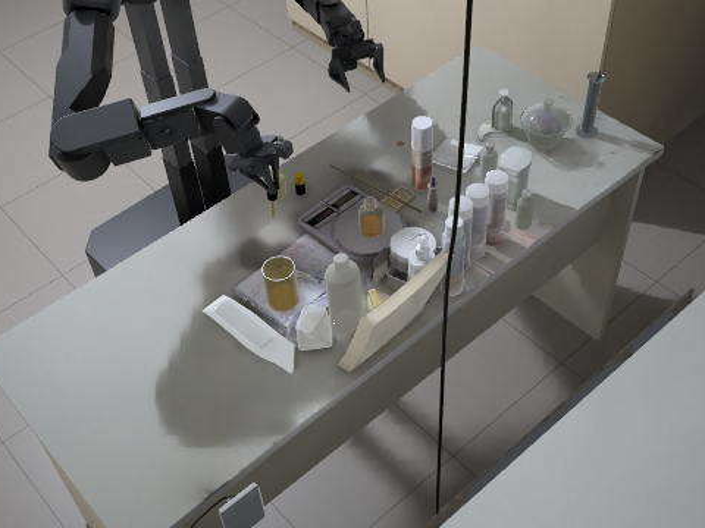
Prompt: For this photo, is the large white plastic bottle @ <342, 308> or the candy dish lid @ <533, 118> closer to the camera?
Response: The large white plastic bottle.

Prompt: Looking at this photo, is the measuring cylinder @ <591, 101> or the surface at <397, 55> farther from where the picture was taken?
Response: The surface at <397, 55>.

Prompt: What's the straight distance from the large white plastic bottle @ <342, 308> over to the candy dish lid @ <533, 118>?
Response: 71 centimeters.

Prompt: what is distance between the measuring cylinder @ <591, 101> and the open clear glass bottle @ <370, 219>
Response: 63 centimeters.

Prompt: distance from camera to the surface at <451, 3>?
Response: 302 centimeters.

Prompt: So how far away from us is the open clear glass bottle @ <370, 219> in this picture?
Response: 195 centimeters.

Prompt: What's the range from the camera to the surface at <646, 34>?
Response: 275 centimeters.

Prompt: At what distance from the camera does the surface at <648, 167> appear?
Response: 323 centimeters.

